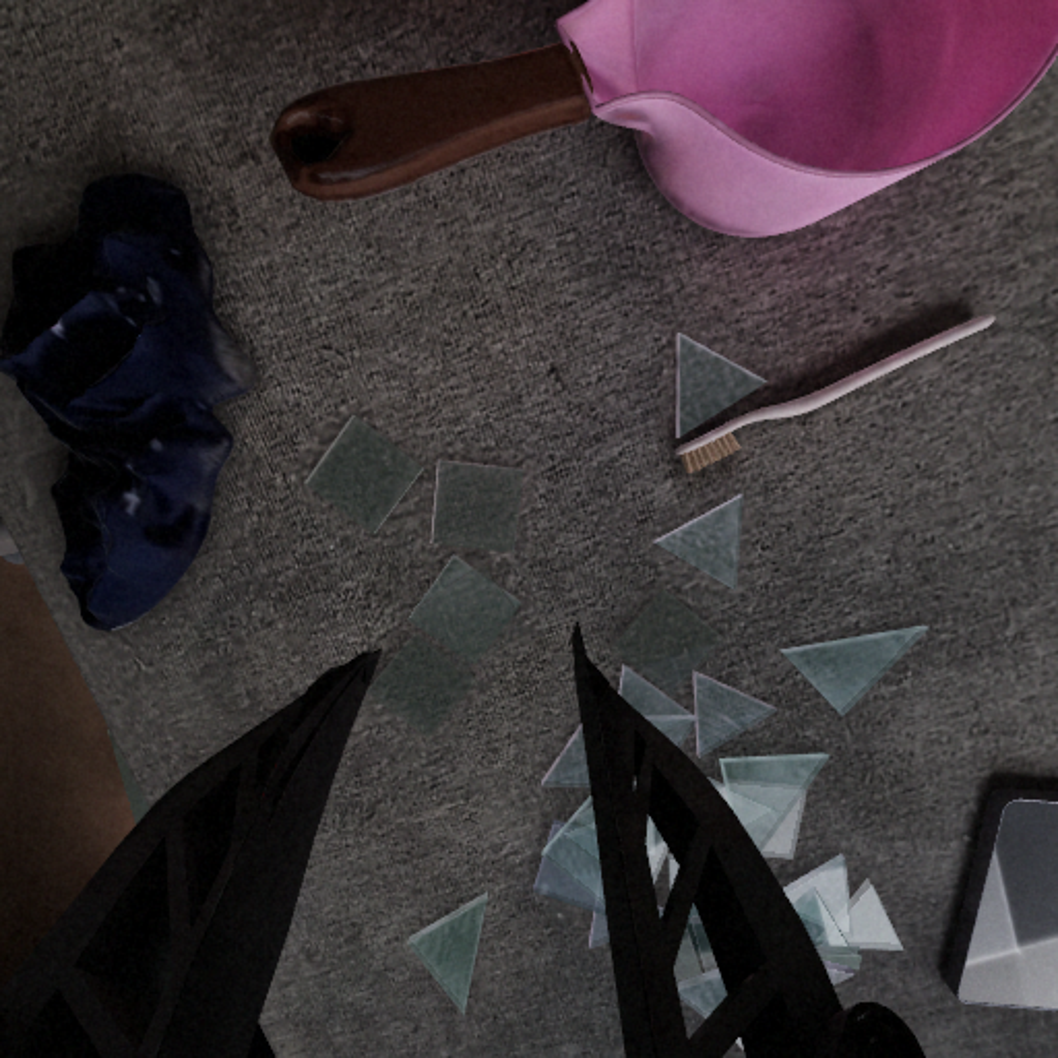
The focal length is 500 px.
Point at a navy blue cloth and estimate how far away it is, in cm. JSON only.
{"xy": [139, 352], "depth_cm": 25.3}
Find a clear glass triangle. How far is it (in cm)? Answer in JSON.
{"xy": [455, 935], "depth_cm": 34.1}
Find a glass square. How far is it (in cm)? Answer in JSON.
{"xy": [356, 470], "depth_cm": 29.3}
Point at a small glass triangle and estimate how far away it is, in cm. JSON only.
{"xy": [839, 906], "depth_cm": 32.8}
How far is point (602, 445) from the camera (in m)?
0.293
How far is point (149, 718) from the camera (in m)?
0.325
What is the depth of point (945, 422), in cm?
28.7
